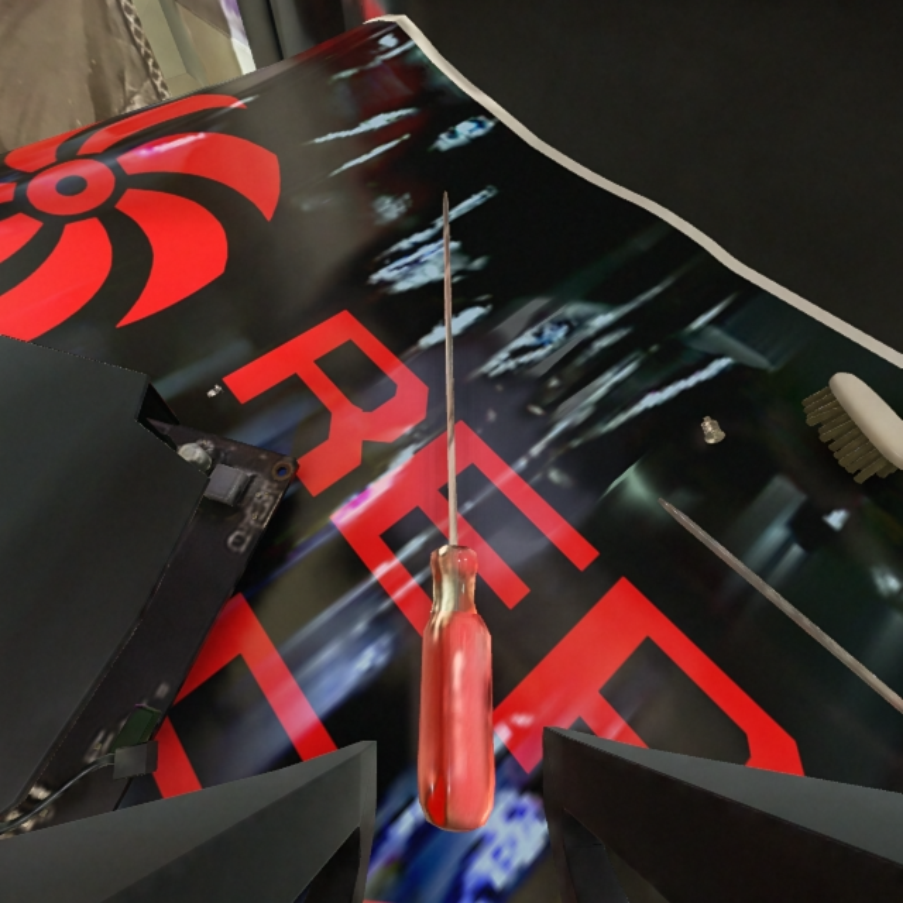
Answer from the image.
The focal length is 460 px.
the spot at pixel (869, 435) axial distance ahead of gripper	4 centimetres.
the spot at pixel (697, 535) lateral offset from the fingertips	6 centimetres to the right.
Image up/down needed from the gripper's centerline for the spot at pixel (872, 23)	Up.
end effector approach distance the spot at pixel (872, 23)	7 centimetres.
TCP lateral offset to the spot at pixel (869, 435)	12 centimetres to the right.
the spot at pixel (697, 535) z-depth	12 centimetres.
fingertip-to-spot at pixel (872, 23) lateral offset	16 centimetres to the right.
